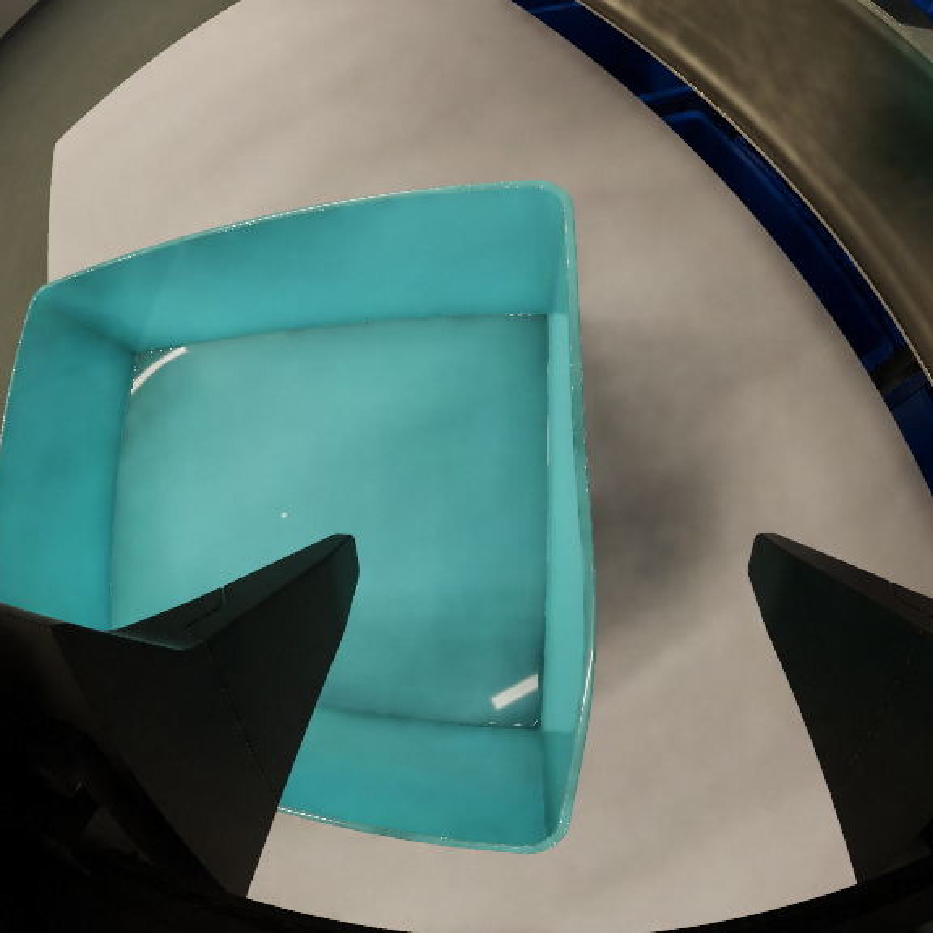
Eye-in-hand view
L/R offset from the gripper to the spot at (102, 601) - Left 27 cm
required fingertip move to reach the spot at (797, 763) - Right 14 cm / down 16 cm / forward 5 cm
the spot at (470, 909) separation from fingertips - 25 cm
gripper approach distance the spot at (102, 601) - 11 cm
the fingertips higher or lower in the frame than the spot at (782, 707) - Higher
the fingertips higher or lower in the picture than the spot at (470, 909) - Higher
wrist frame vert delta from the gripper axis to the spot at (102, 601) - Down 12 cm
